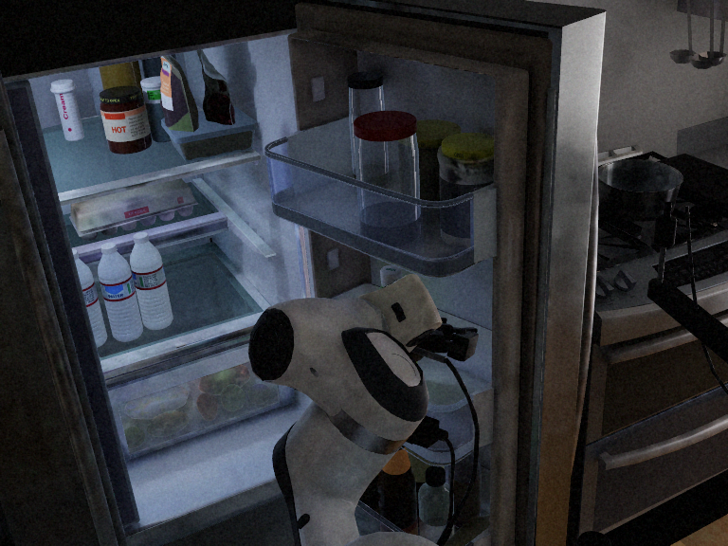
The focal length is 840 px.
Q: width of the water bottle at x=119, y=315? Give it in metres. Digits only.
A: 0.06
